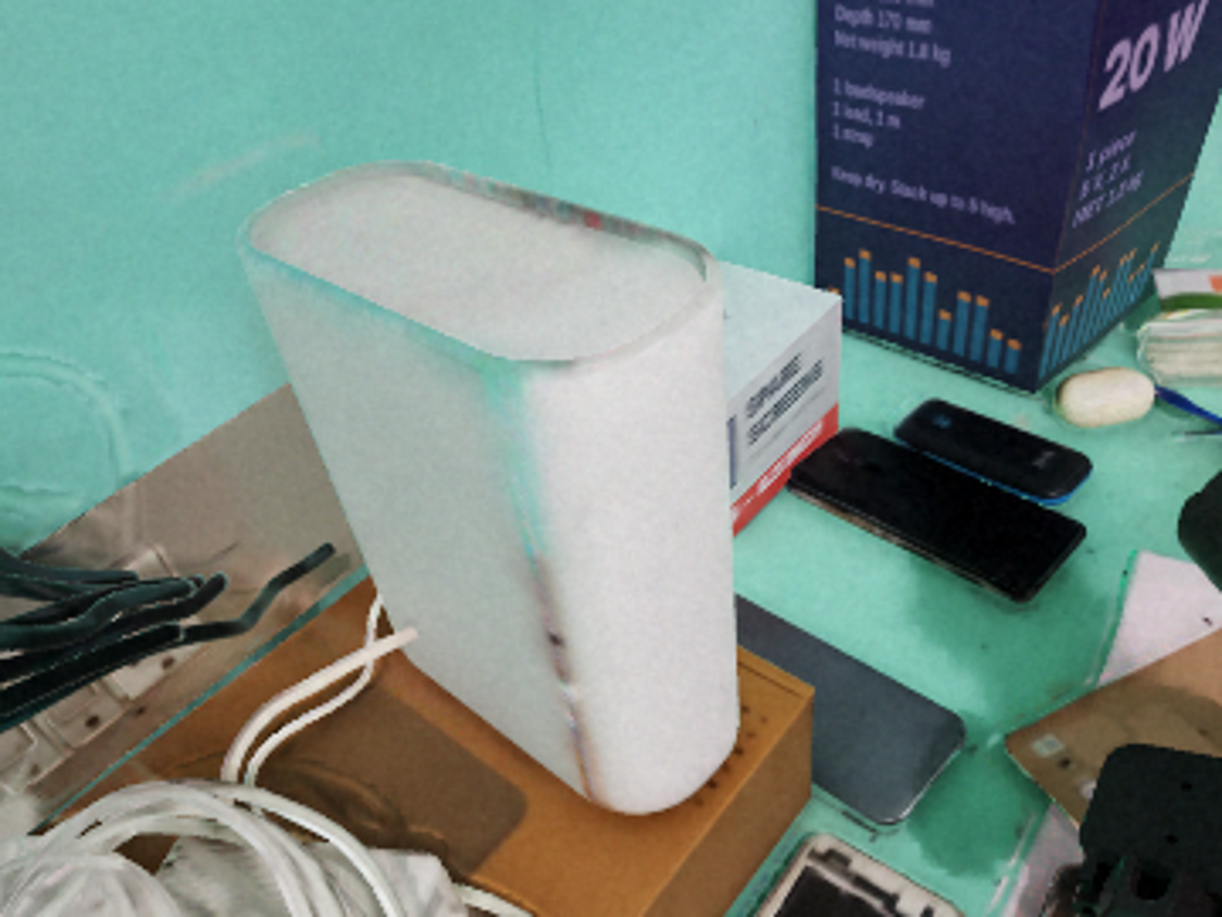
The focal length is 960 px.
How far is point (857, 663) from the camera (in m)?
0.50
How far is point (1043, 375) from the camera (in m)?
0.65
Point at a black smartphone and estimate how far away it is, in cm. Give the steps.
Position in the image: (945, 500)
Endpoints: (805, 457), (1058, 567)
Apparent size = √((1058 − 805)² + (567 − 457)²) = 276 px
Physical size ≈ 16.4 cm
Distance = focal length × physical size ÷ apparent size = 960 × 16.4 ÷ 276 = 57.0 cm
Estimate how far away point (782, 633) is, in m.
0.52
